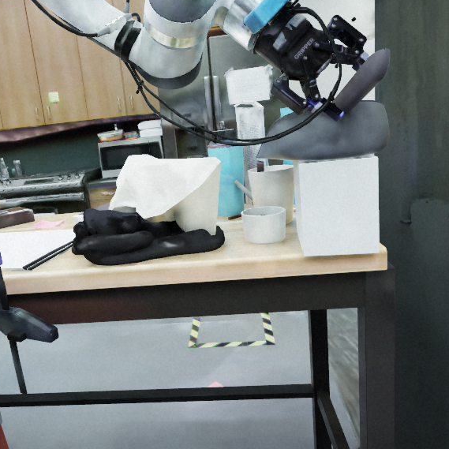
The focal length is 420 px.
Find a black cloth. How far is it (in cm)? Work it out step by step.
Location: (130, 244)
Edge pixels: (75, 235), (220, 246)
Span in the image = sqrt((220 - 75)**2 + (246 - 235)**2) = 145 px
Physical span ~ 26.6 cm
Depth = focal length * physical span / span in the image = 420 * 26.6 / 145 = 77.0 cm
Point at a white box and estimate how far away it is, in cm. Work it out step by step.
Location: (328, 192)
Edge pixels: (335, 159), (339, 254)
Span in the image = sqrt((339 - 335)**2 + (254 - 159)**2) = 95 px
Physical span ~ 15.4 cm
Depth = focal length * physical span / span in the image = 420 * 15.4 / 95 = 68.1 cm
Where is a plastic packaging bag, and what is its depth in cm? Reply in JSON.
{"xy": [251, 117], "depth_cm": 109.7}
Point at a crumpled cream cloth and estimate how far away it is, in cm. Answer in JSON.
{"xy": [170, 200], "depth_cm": 78.5}
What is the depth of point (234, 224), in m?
0.957
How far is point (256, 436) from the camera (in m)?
1.685
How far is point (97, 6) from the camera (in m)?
0.652
